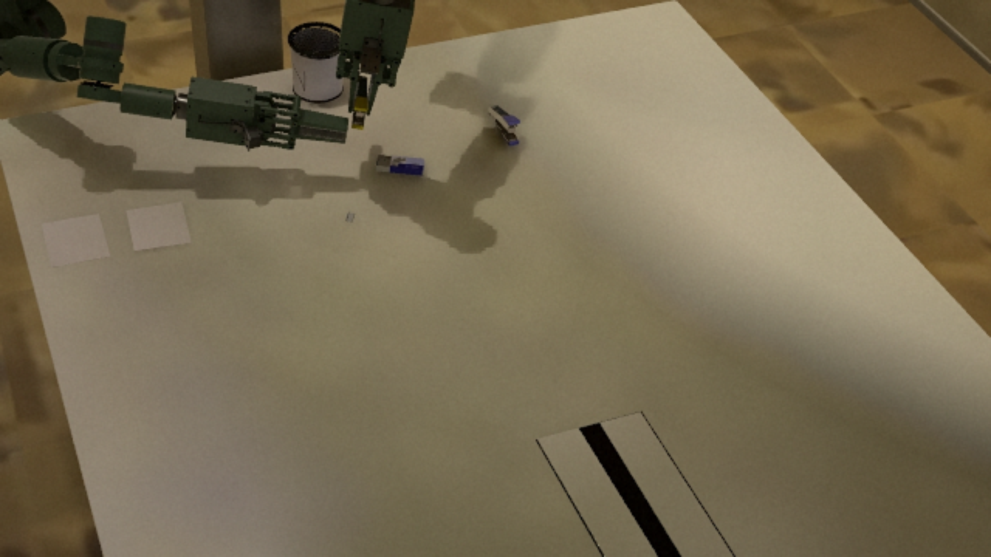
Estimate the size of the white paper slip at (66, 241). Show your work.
Physical size ≈ 7.8 cm
Opposite edges: (46, 245), (103, 234)
Size in the image = √((103 − 46)² + (245 − 234)²) = 58 px
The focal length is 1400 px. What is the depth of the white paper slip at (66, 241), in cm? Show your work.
Depth = focal length × physical size ÷ size in the image = 1400 × 7.8 ÷ 58 = 188.3 cm
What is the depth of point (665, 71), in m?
2.376
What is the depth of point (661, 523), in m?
1.667
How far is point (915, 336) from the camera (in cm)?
193.3
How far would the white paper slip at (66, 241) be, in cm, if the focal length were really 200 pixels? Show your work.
Depth = focal length × physical size ÷ size in the image = 200 × 7.8 ÷ 58 = 26.9 cm
